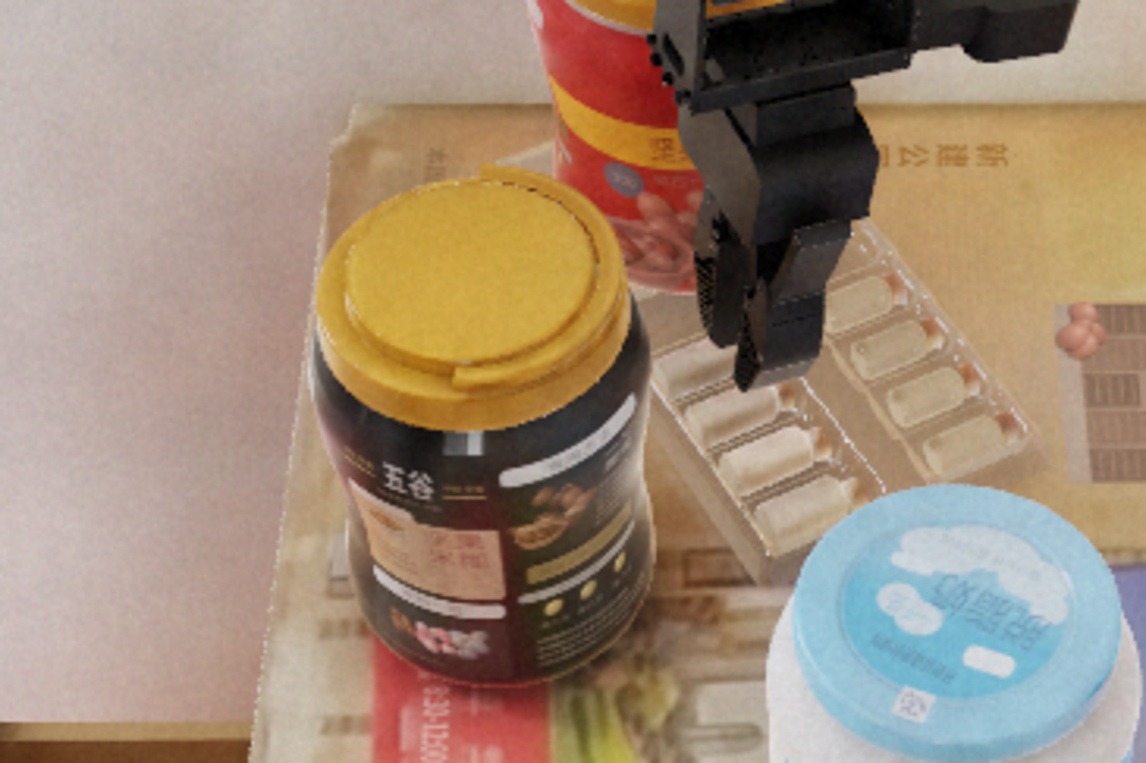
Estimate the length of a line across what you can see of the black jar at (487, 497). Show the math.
True size ≈ 12.3 cm
Edge pixels: (348, 516), (643, 477)
Size in pixels = √((643 − 348)² + (516 − 477)²) = 298 px
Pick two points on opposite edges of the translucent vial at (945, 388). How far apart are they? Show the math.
True size ≈ 4.2 cm
Edge pixels: (891, 411), (975, 376)
Size in pixels = √((975 − 891)² + (411 − 376)²) = 91 px
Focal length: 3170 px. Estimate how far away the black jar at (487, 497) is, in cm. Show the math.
Distance from the camera = focal length × true size / size in pixels = 3170 × 12.3 / 298 = 130.8 cm
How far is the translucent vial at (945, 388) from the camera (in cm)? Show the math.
Distance from the camera = focal length × true size / size in pixels = 3170 × 4.2 / 91 = 146.3 cm
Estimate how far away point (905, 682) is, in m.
1.168
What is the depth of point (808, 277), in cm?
130.1
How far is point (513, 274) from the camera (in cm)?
126.1
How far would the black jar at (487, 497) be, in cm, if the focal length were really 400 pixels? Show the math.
Distance from the camera = focal length × true size / size in pixels = 400 × 12.3 / 298 = 16.5 cm
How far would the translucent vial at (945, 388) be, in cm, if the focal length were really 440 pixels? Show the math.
Distance from the camera = focal length × true size / size in pixels = 440 × 4.2 / 91 = 20.3 cm
